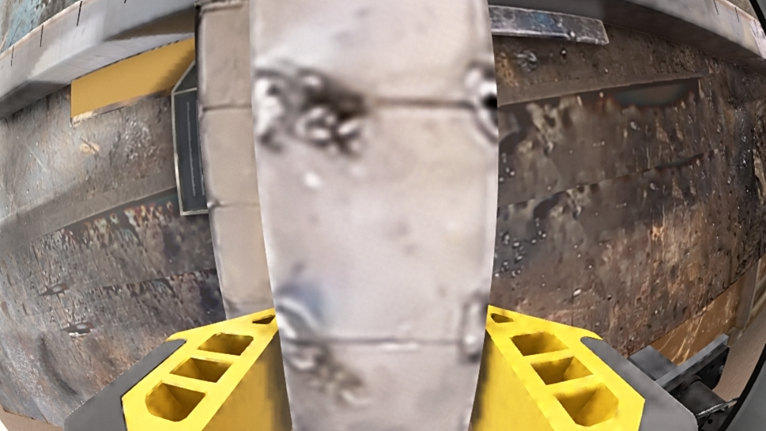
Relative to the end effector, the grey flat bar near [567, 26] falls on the right.
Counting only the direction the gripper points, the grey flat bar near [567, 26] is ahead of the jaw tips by 6.4 in.
